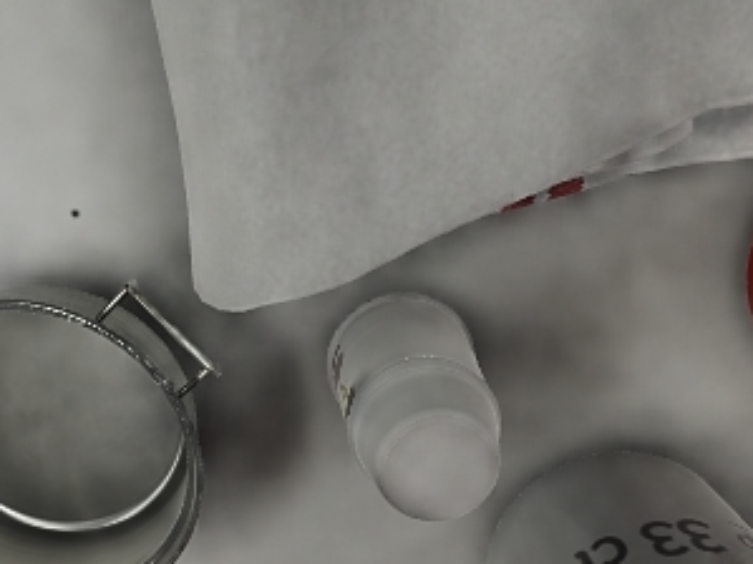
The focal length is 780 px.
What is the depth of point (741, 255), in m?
0.233
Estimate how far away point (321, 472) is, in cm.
25.9
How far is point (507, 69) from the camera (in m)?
0.191
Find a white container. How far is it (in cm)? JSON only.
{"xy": [426, 389], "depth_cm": 18.1}
